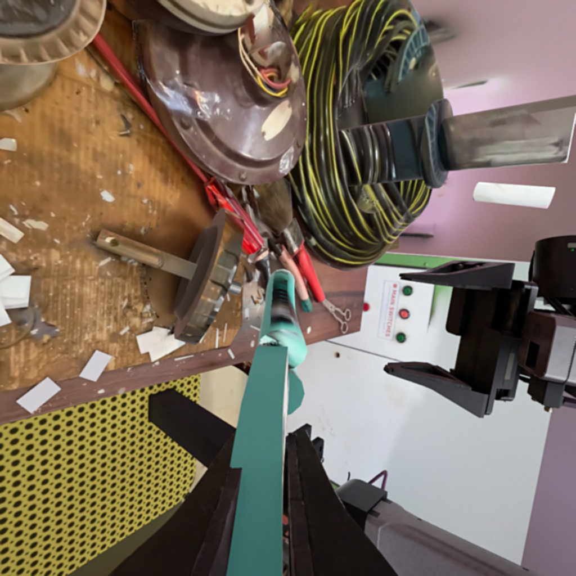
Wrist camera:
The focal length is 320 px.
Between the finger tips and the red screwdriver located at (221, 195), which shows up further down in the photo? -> the finger tips
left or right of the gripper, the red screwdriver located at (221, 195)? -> left
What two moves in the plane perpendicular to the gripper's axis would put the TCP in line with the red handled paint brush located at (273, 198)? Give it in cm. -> left by 1.3 centimeters; up by 3.4 centimeters
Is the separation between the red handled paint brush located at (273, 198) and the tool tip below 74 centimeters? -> yes
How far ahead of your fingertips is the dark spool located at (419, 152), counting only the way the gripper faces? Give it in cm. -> 36.8 centimeters
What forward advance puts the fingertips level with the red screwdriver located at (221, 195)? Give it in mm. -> 286 millimeters
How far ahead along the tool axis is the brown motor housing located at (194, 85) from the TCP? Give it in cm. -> 24.2 centimeters
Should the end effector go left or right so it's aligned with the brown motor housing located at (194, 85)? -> left
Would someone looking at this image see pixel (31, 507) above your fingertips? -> no
